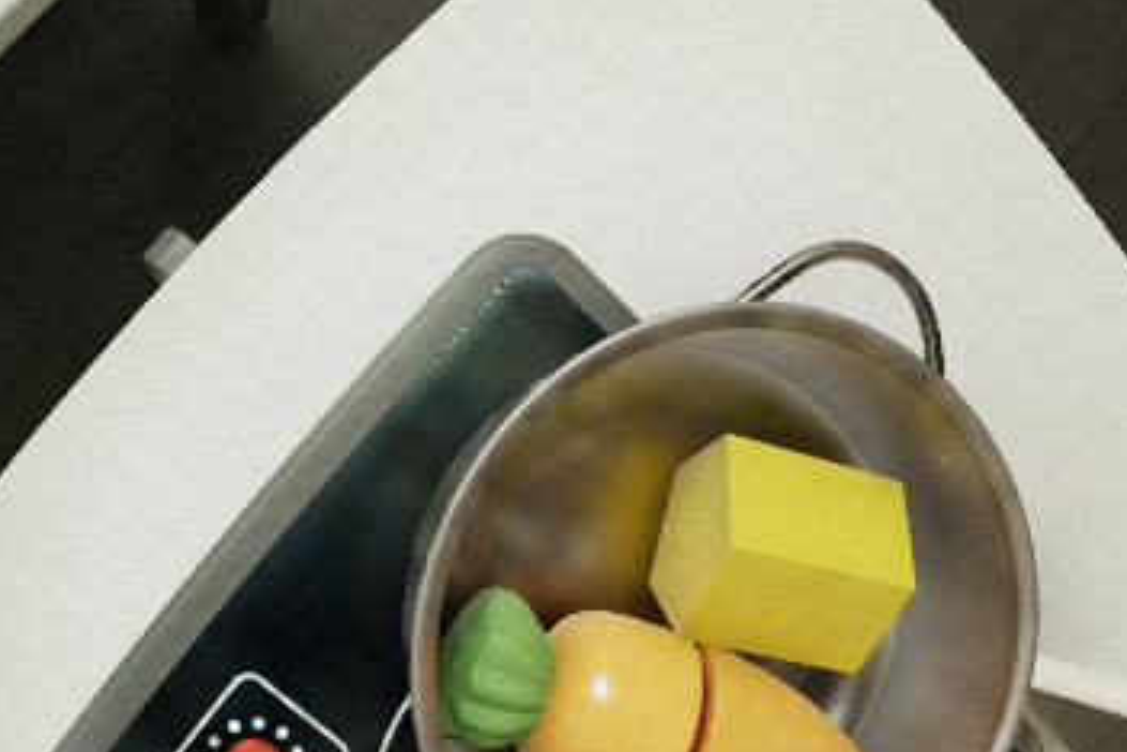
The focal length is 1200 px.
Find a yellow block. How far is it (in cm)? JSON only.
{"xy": [736, 551], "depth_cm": 21.6}
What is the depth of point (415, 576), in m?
0.212
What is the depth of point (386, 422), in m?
0.230
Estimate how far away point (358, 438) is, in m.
0.228
